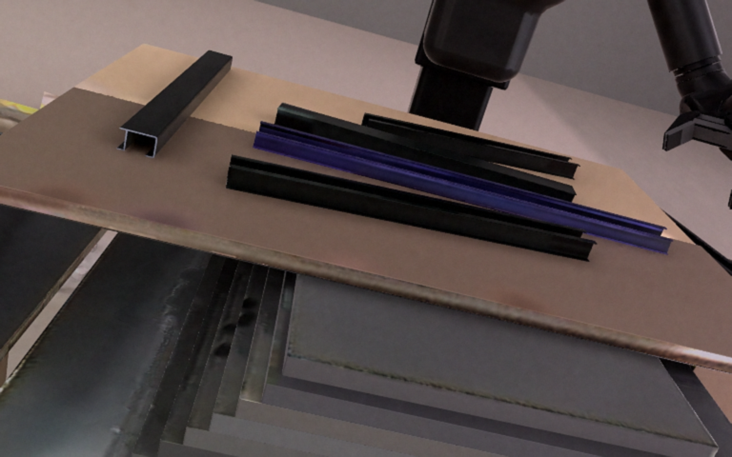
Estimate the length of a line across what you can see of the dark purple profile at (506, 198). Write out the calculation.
Physical size ~ 52.0 cm
Endpoints: (256, 134), (672, 241)
Size in the image = sqrt((672 - 256)**2 + (241 - 134)**2) = 430 px
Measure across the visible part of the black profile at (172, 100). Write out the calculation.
Physical size ~ 4.7 cm
Endpoints: (162, 90), (189, 116)
Size in the image = sqrt((189 - 162)**2 + (116 - 90)**2) = 37 px
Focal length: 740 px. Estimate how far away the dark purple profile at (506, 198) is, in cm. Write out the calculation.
Distance from the camera = focal length * physical size / size in the image = 740 * 52.0 / 430 = 89.5 cm
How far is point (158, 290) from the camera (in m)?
0.80
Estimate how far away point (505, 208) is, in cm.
89.2
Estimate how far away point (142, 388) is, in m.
0.65
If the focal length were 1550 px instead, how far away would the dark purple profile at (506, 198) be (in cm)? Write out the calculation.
Distance from the camera = focal length * physical size / size in the image = 1550 * 52.0 / 430 = 187.4 cm
